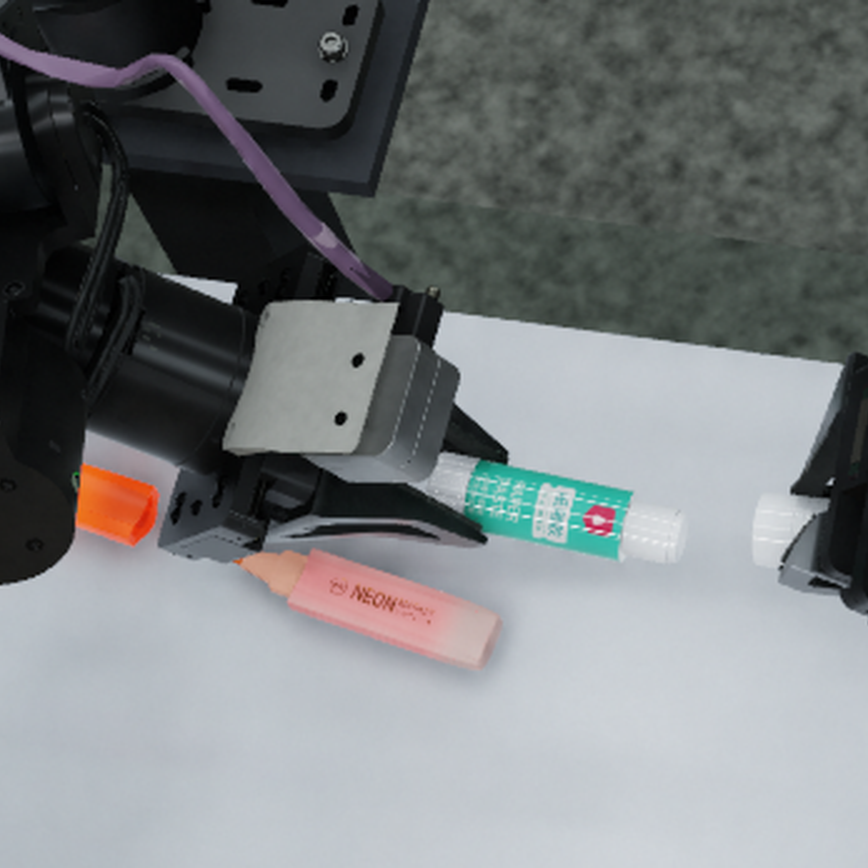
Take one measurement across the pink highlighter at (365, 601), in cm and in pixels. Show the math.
Physical span ≈ 2.5 cm
Opposite edges: (355, 632), (376, 570)
Span in the image = sqrt((376 - 355)^2 + (632 - 570)^2) = 65 px
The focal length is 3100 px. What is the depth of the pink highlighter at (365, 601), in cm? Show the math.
Distance = focal length * physical span / span in the image = 3100 * 2.5 / 65 = 119.2 cm
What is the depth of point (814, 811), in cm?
111.9
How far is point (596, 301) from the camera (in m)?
1.937
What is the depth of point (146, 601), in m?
1.186
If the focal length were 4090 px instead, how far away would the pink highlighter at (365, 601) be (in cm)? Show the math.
Distance = focal length * physical span / span in the image = 4090 * 2.5 / 65 = 157.3 cm
